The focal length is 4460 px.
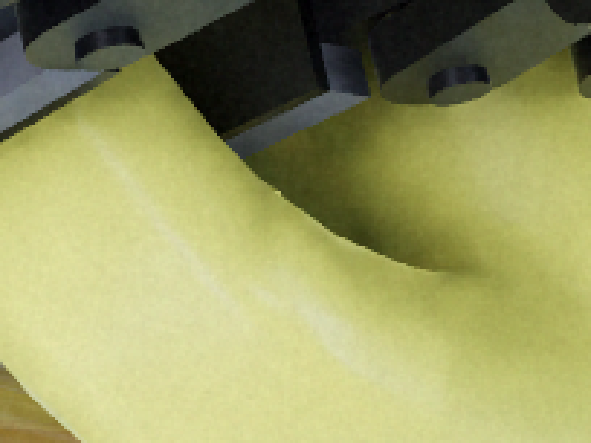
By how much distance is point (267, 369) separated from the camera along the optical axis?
336mm

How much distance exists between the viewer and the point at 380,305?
33.9 cm

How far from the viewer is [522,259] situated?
0.361 metres

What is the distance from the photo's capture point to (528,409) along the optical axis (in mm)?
348

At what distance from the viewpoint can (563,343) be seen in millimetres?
354

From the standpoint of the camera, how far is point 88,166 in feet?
1.110

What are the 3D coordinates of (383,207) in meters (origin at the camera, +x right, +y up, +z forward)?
(0.007, 0.001, 0.368)

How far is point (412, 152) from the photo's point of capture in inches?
14.51

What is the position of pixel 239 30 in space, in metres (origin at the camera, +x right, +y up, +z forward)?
(-0.004, 0.015, 0.350)

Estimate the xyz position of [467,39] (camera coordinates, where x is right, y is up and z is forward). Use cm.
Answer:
(1.3, 1.4, 33.8)

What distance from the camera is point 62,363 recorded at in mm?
340

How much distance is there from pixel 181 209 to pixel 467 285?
2.8 centimetres

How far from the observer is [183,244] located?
335 millimetres
